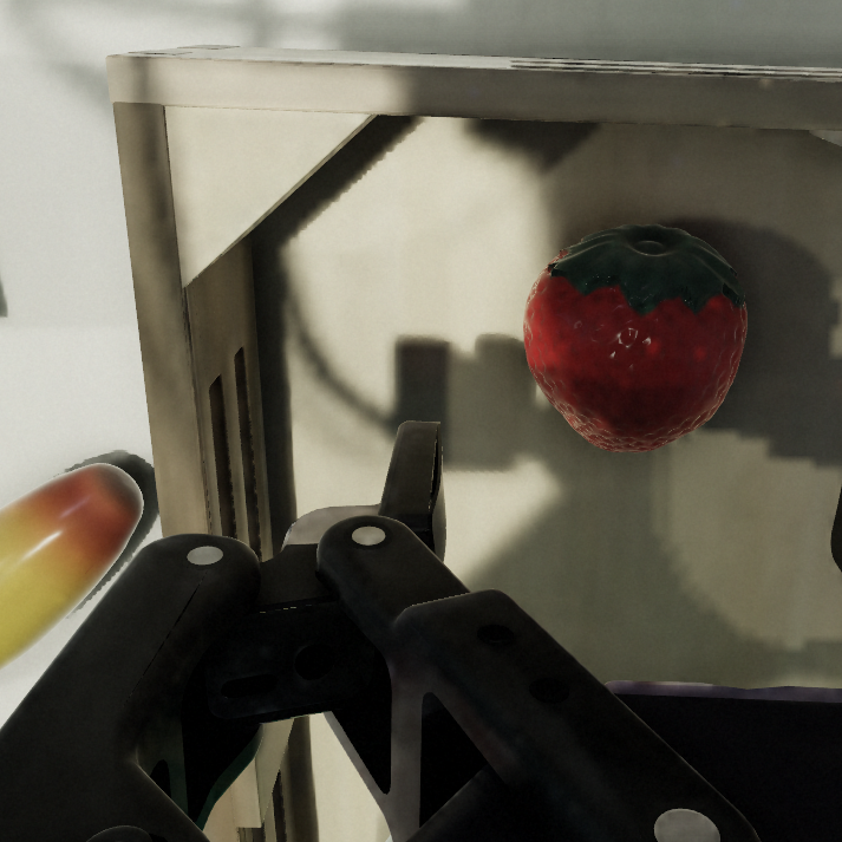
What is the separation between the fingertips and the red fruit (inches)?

Around 1.0 inches

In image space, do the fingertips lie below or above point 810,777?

Above

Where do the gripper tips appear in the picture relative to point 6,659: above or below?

Above

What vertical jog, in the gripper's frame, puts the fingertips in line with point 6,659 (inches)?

Down 2.7 inches

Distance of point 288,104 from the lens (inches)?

Around 6.1 inches

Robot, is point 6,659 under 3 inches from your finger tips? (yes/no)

No

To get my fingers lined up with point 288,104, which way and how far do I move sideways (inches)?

Left 2.3 inches

